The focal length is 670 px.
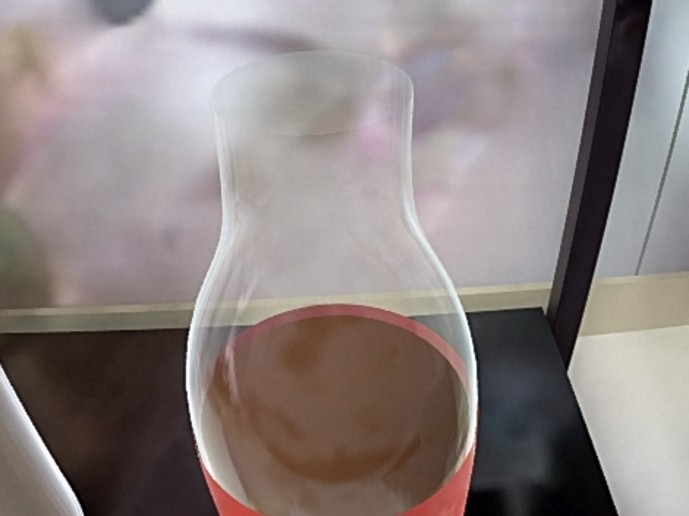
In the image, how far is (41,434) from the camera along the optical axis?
231 mm

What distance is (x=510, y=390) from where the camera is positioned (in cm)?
24.2

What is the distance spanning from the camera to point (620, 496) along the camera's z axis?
23.6 cm

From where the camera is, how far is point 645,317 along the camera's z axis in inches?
11.85

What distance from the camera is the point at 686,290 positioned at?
0.292 m

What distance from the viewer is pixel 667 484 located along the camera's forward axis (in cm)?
23.8

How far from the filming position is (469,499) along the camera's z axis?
0.207 metres

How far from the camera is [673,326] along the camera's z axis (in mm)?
307
